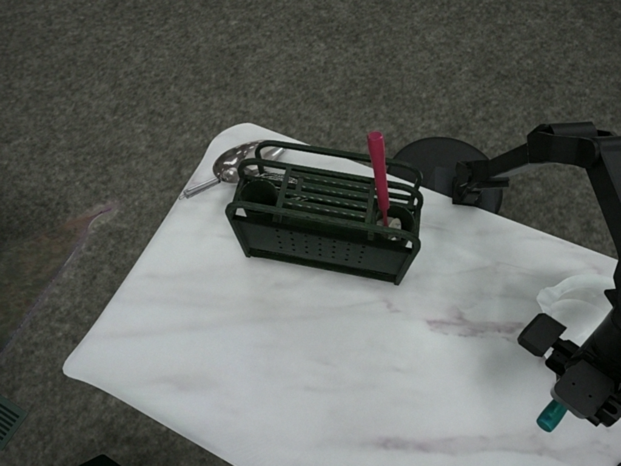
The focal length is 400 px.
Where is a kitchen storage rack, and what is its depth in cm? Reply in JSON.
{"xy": [339, 199], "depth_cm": 66.6}
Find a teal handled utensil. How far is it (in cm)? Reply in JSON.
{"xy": [553, 409], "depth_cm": 57.9}
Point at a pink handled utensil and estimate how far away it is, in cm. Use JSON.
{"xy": [379, 158], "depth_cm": 61.5}
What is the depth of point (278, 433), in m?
0.764
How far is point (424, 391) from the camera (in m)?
0.787
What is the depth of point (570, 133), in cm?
55.0
